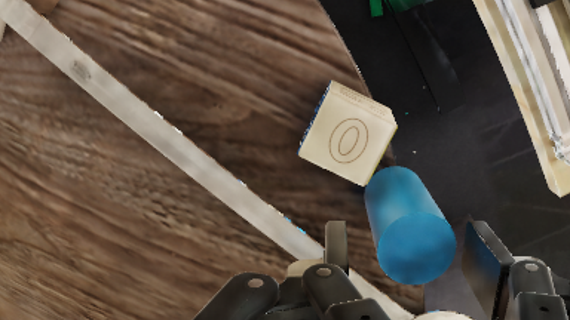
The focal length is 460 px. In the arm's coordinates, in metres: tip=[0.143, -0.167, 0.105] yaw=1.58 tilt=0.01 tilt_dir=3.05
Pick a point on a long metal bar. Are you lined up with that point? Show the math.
Long metal bar: pixel (27, 24)
Spot straight below the gripper: (388, 197)
Offset right in the image ≈ -0.151 m
Offset up in the image ≈ 0.089 m
Image right, in the arm's axes = (cos(yaw), sin(yaw)) = (cos(1.58), sin(1.58)) = (-0.009, 1.000)
Image up, in the arm's axes = (-sin(yaw), cos(yaw)) = (-1.000, -0.009)
Move = offset right · image right + offset up · image up = -0.151 · (-0.009, 1.000) + 0.089 · (-1.000, -0.009) = (-0.088, -0.152) m
Target = tip + move = (0.143, -0.167) + (-0.088, -0.152) = (0.055, -0.319) m
Distance to move = √((-0.088)² + (-0.152)²) = 0.176 m
Lined up (within 0.02 m)? 0.176 ≥ 0.02, so no
